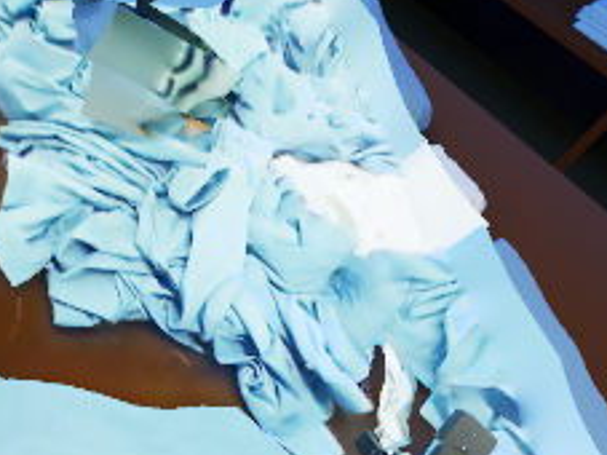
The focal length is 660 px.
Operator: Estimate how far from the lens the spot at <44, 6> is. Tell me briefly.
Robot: Maybe 119.4 cm.
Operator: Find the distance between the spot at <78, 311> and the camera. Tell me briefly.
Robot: The camera is 92.6 cm from the spot at <78, 311>.
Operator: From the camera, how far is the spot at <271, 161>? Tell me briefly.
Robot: I'd say 119.8 cm.
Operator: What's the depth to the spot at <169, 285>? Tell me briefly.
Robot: 97.6 cm or so.
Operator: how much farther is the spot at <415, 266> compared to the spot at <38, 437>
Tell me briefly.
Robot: Around 37.7 cm, I think.
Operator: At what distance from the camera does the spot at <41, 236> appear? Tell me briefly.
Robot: Roughly 96.8 cm.
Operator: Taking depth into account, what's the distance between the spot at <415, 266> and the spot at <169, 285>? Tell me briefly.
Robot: I'd say 43.9 cm.
